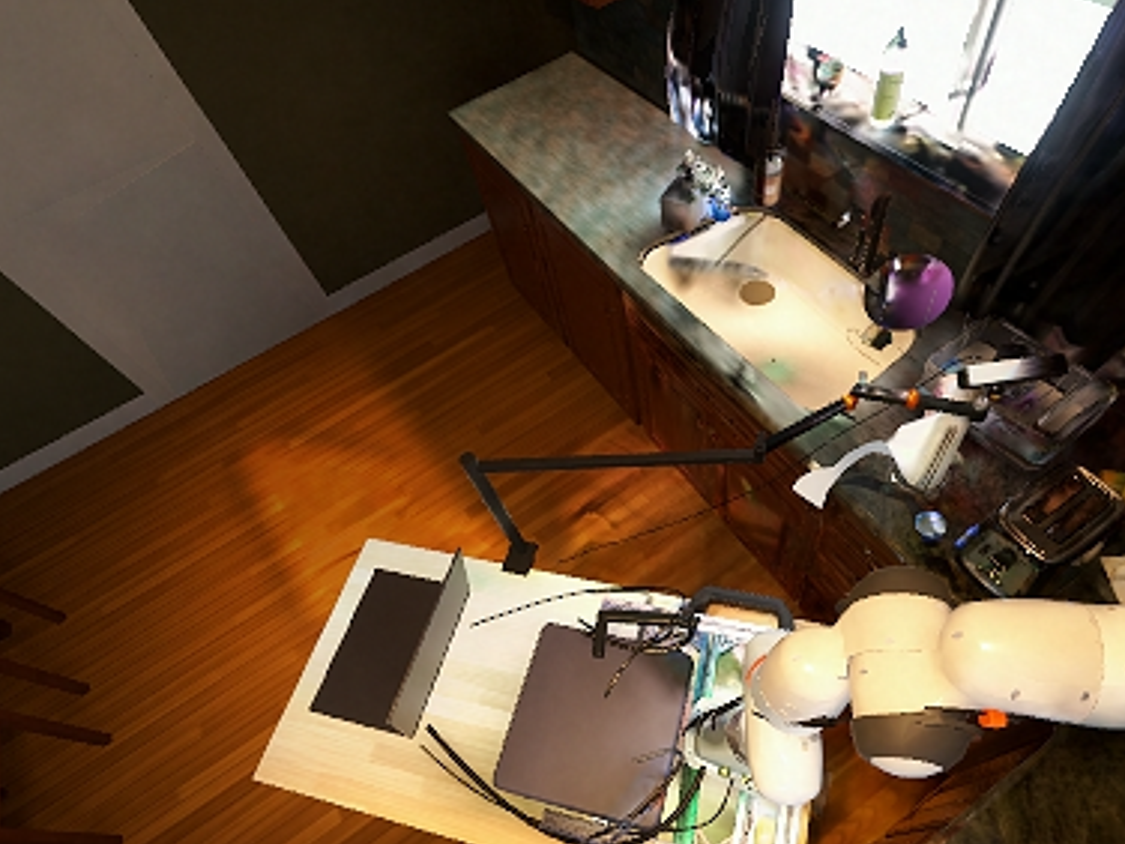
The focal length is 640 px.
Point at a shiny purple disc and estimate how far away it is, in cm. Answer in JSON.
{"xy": [905, 300], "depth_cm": 143.7}
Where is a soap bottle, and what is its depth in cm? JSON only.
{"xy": [890, 82], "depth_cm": 150.9}
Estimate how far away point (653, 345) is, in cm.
194.6
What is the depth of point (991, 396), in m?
1.09
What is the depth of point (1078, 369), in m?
1.38
